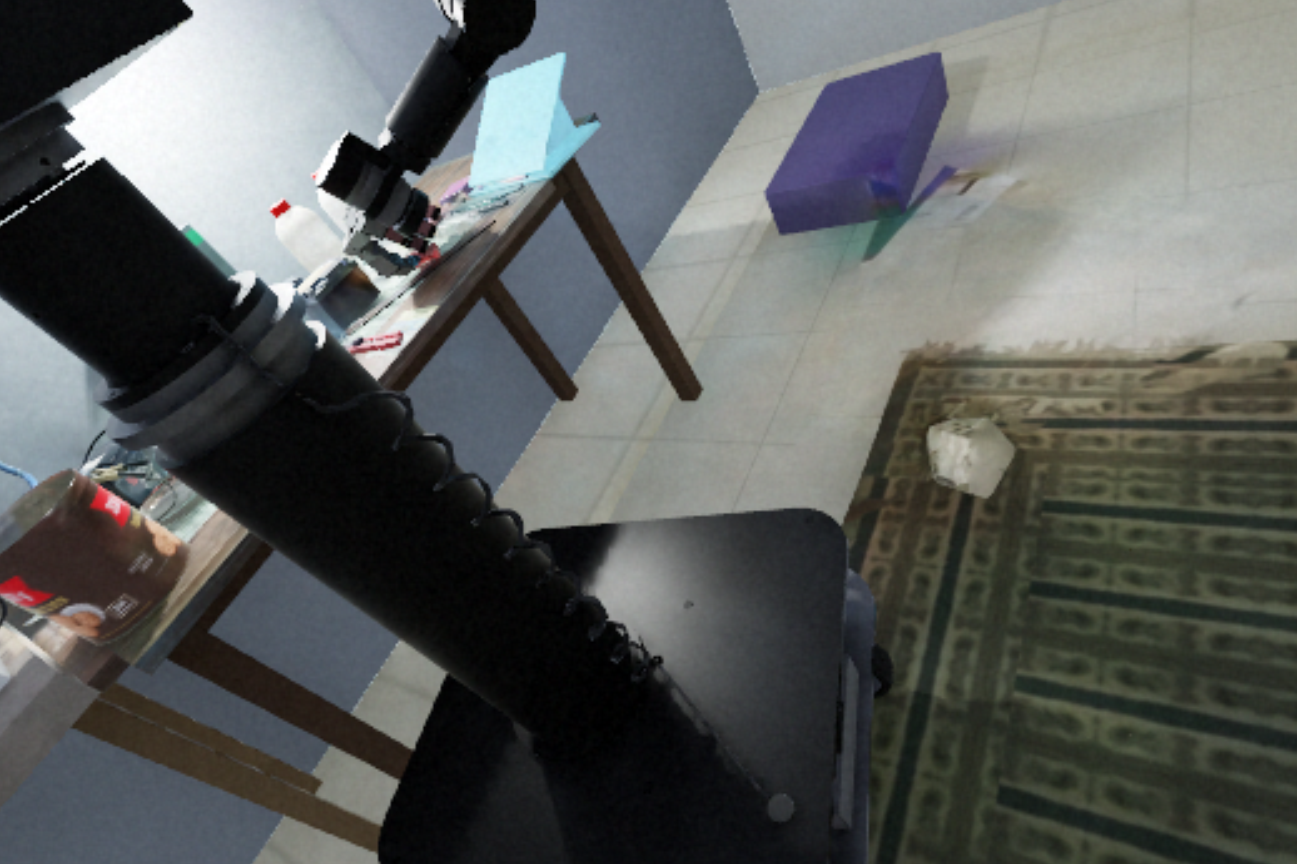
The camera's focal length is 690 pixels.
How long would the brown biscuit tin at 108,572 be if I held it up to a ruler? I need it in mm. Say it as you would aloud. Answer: Two hundred twenty-nine millimetres.
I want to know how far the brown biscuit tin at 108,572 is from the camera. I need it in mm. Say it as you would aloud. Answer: Eight hundred nineteen millimetres.
